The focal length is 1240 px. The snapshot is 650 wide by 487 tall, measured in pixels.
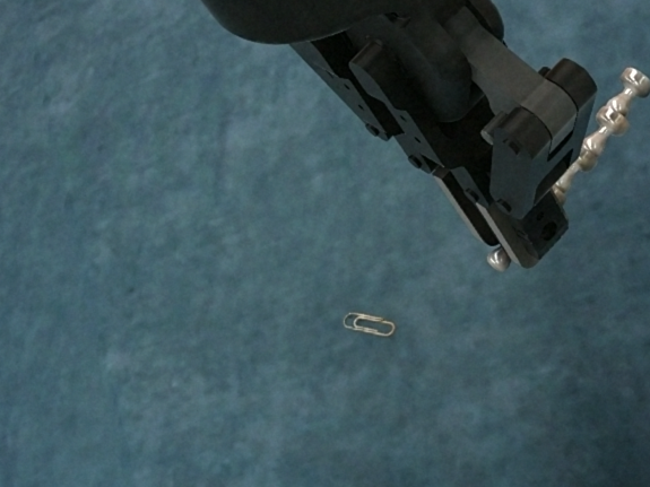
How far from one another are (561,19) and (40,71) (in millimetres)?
360

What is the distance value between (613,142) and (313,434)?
0.568 ft

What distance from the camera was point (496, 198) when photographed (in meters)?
0.344

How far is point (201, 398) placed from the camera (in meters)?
0.564

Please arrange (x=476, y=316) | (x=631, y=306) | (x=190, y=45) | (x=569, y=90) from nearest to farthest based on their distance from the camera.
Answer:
(x=569, y=90) < (x=631, y=306) < (x=476, y=316) < (x=190, y=45)

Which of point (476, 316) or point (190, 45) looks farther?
point (190, 45)

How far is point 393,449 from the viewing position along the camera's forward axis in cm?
49.0

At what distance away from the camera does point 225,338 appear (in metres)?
0.574

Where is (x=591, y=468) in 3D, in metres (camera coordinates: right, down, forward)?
(0.095, 0.081, 0.437)

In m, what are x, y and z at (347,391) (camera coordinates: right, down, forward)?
(0.009, 0.062, 0.518)

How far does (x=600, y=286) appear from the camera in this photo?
473 mm

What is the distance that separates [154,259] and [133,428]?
9.3 cm

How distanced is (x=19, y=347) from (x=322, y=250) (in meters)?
0.188

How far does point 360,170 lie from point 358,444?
5.50 inches

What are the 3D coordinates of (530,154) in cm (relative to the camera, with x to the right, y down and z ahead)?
(4.9, -2.1, 29.2)

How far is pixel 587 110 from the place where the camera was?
0.304 m

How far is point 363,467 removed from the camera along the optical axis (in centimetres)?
49.4

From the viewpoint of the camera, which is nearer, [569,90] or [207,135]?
[569,90]

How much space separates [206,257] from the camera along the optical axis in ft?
1.999

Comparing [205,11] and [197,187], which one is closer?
[197,187]

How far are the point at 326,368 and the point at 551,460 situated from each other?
120mm

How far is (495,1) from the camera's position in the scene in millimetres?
584

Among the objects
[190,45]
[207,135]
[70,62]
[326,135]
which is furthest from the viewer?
[70,62]
